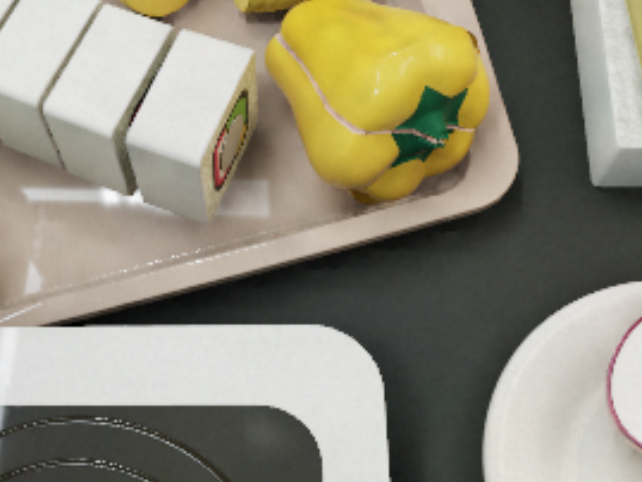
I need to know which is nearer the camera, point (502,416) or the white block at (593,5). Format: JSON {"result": "point (502,416)"}
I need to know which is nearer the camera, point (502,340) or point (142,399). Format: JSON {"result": "point (142,399)"}
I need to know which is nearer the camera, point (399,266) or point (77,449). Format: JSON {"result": "point (77,449)"}
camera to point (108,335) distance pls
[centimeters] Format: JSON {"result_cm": 21.0}
